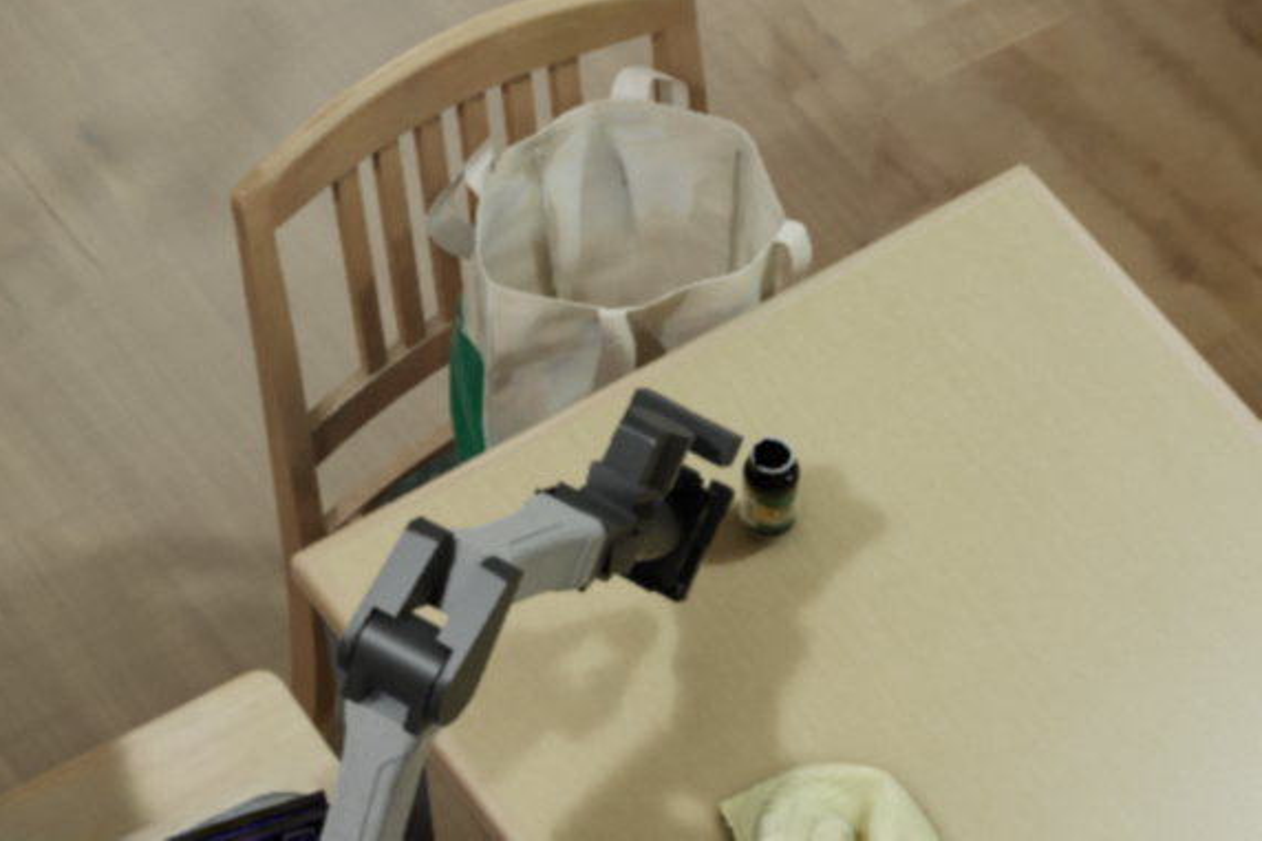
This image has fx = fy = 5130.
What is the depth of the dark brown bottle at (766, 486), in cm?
423.0
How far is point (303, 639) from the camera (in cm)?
478.1
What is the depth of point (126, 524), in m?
5.19
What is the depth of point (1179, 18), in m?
5.60
